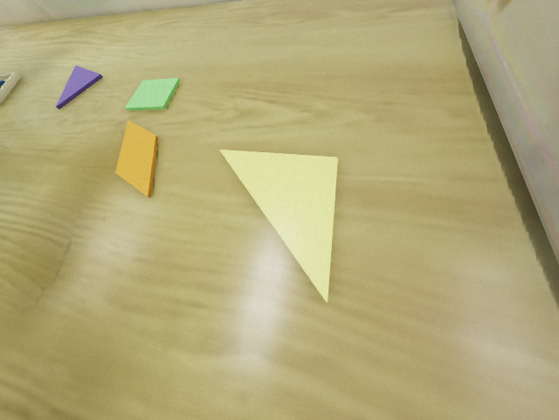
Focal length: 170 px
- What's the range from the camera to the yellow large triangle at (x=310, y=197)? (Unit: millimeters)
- 98 mm
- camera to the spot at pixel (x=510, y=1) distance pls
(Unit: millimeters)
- 94 mm
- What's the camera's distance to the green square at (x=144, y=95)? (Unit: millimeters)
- 161 mm
